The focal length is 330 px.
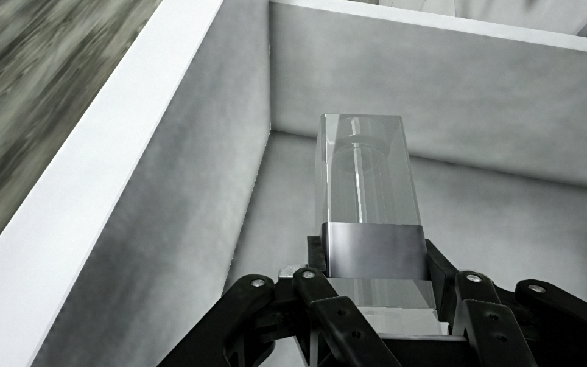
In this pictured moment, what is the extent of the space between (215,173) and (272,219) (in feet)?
0.287

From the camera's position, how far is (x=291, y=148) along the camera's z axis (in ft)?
0.796

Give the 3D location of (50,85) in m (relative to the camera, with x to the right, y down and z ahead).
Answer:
(-0.887, -0.357, 1.188)

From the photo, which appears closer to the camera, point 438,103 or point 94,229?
point 94,229

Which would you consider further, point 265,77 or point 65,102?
point 65,102

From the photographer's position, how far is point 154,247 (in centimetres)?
8.9

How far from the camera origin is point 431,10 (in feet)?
1.676

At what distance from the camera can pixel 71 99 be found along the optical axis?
1159 millimetres

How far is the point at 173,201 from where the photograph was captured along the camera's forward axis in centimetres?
9.6

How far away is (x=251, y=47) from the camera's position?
0.493ft

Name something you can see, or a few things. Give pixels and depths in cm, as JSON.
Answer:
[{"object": "clear square bottle", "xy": [377, 247], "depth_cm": 14.6}]

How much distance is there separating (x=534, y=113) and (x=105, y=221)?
0.738 ft

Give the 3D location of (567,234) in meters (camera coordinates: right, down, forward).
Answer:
(0.182, 0.034, 0.218)

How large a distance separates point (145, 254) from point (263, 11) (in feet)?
0.428

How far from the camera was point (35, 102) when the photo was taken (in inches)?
45.01

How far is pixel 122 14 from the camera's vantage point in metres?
1.418

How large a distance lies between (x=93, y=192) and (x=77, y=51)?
5.098ft

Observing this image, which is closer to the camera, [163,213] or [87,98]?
[163,213]
